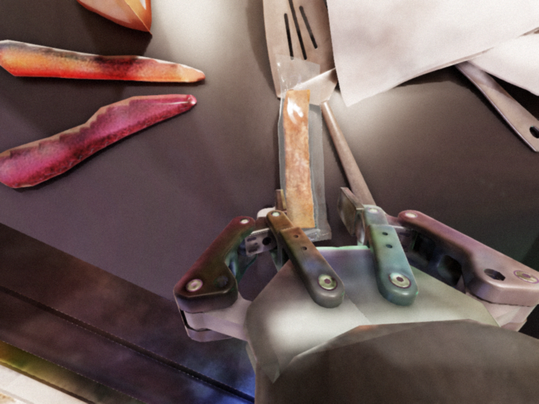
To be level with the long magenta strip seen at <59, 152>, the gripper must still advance 2.4 cm.
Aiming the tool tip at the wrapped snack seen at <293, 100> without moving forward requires 1.4 cm left and 7.1 cm up.
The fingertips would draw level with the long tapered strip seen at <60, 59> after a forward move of 5.4 cm.
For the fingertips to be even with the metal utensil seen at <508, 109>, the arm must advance 4.3 cm.
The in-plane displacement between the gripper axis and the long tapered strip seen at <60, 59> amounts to 20.7 cm left and 10.1 cm up.
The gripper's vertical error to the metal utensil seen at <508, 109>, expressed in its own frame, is 6.4 cm up.
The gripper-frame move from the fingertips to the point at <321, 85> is 1.1 cm right, 8.2 cm up and 5.2 cm forward.
